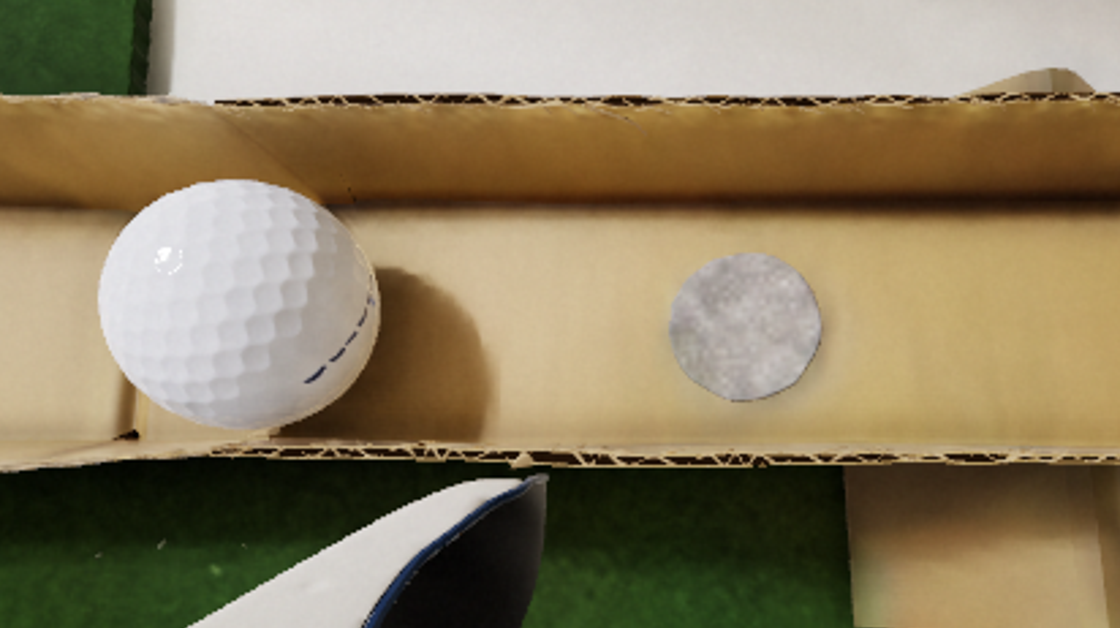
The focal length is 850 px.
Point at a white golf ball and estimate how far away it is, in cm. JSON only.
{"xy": [205, 314], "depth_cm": 12.7}
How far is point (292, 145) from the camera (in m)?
0.157
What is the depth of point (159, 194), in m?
0.175
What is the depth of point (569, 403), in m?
0.160
